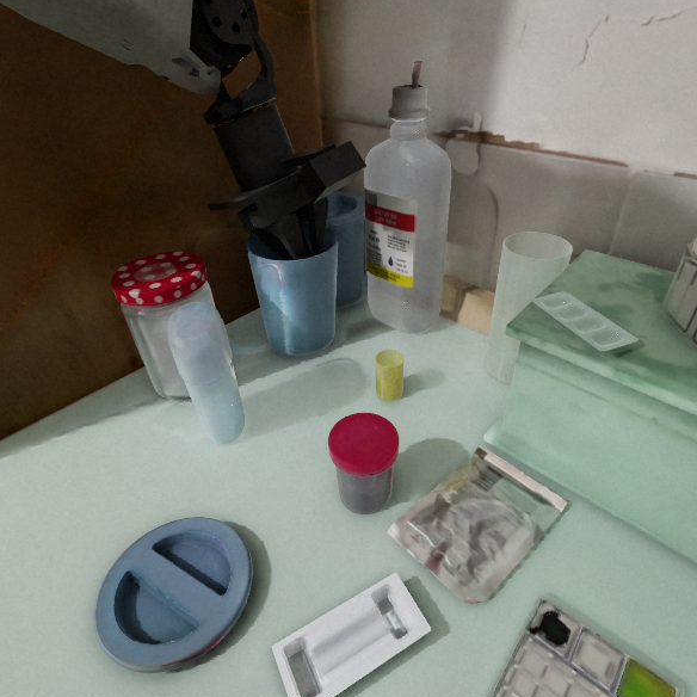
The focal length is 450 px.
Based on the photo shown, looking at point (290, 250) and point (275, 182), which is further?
point (290, 250)

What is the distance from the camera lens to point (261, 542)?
31.4 centimetres

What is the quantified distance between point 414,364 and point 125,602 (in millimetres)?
302

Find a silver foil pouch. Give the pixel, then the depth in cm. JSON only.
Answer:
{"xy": [469, 559], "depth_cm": 29.1}

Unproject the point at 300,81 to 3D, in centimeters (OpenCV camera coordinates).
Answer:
(-5.5, -30.5, 51.2)

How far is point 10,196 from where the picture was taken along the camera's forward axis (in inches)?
14.46

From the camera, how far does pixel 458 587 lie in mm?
280

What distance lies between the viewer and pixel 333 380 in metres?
0.44

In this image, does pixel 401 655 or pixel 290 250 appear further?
pixel 290 250

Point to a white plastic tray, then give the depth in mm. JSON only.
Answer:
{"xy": [343, 634], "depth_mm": 259}

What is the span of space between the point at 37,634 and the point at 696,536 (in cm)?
40.1

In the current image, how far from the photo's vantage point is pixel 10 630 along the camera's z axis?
27.9 centimetres

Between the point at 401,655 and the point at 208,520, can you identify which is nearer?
the point at 401,655

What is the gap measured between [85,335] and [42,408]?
0.273 ft

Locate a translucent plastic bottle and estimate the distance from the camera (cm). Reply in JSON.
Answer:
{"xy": [390, 198], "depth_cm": 41.3}

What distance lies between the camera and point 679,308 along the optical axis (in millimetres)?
275

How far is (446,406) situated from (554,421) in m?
0.11

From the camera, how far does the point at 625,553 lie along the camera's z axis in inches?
11.59

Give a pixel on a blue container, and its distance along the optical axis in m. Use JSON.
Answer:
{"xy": [310, 303], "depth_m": 0.434}

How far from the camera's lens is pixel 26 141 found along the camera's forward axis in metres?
0.36

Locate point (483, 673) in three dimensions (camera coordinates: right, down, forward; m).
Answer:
(0.073, 0.175, 0.248)
